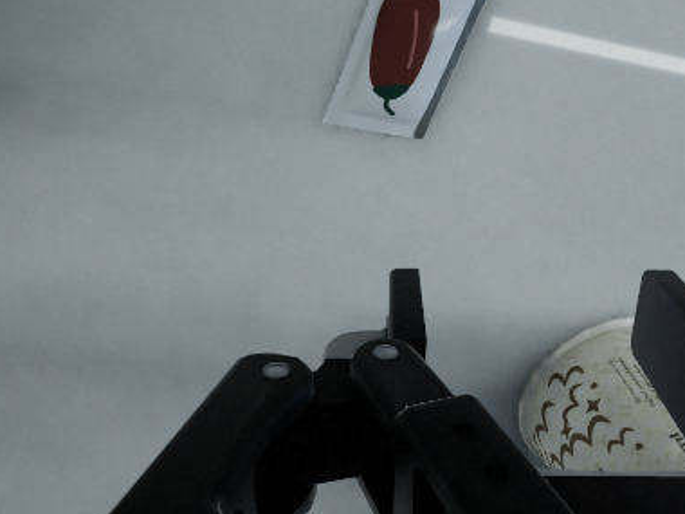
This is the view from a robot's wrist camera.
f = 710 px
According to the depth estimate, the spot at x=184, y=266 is 10.5 in from the camera.
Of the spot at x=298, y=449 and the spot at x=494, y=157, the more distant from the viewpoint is the spot at x=494, y=157.
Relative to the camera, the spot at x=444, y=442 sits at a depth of 3.6 in.
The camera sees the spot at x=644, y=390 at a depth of 10.5 in.
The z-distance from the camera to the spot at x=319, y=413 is 4.6 in.
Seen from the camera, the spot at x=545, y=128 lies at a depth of 10.2 in.
